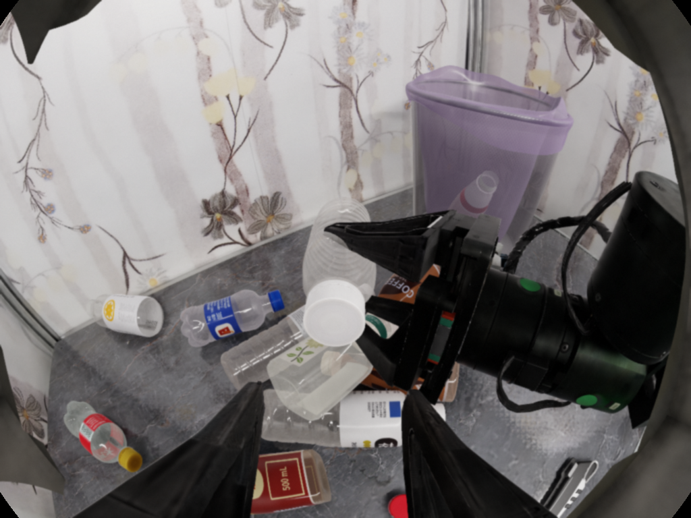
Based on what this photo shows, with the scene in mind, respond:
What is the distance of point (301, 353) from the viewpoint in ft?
0.83

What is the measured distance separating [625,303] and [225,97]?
54.6cm

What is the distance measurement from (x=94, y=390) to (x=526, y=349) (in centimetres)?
56.8

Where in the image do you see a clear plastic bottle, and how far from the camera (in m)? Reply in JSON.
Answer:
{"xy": [355, 268], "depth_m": 0.160}

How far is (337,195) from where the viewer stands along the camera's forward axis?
0.65m

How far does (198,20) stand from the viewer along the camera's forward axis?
30.1 cm

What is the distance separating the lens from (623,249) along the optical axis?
2.86 inches

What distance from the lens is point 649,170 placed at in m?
0.33

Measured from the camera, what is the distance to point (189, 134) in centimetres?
41.1

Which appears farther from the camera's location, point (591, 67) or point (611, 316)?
point (591, 67)

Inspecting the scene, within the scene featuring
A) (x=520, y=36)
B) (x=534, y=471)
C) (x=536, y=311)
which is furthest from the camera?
(x=520, y=36)

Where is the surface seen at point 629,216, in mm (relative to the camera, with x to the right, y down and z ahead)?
(105, -16, 69)

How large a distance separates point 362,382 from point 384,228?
8.55 inches

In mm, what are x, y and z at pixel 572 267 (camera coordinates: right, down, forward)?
(461, 17, 456)

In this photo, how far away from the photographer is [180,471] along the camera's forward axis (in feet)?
0.14

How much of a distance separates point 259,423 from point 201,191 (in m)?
0.49

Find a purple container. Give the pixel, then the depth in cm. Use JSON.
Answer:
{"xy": [513, 110], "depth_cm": 26.0}

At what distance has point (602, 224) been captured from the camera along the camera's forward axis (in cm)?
15.2

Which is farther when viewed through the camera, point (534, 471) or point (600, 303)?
point (534, 471)
